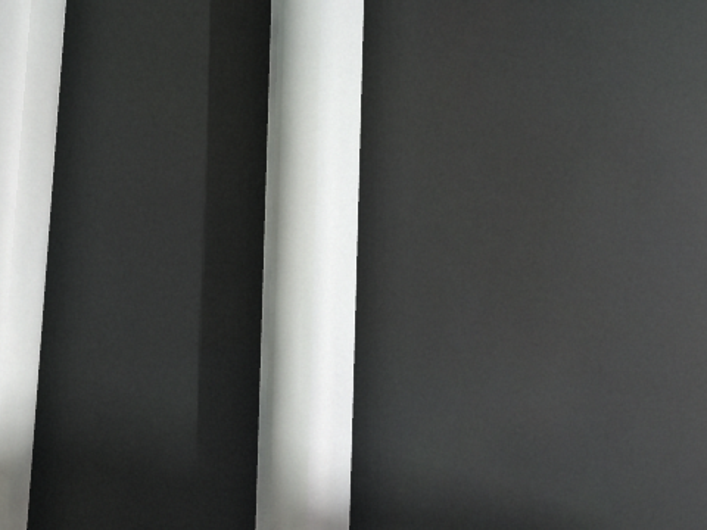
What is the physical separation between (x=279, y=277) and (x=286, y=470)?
0.062ft

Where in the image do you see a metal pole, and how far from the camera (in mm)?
(292, 283), 86 mm

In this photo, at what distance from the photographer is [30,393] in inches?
3.51

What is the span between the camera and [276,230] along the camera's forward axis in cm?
8.8

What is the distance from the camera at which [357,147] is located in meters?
0.090

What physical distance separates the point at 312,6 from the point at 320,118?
0.011m

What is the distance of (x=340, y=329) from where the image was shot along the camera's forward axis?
0.287 ft

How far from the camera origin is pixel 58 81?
9.1cm

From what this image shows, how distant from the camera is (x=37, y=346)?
0.296 feet

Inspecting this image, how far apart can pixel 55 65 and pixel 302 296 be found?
0.035 metres

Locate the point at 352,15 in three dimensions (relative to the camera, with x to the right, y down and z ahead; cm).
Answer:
(0.0, -2.5, 8.9)

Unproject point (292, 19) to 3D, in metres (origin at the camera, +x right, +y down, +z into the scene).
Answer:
(-0.006, -0.024, 0.087)

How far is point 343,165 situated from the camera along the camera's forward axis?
88mm

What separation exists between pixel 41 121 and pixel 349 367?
0.040m

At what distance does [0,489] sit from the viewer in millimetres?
86
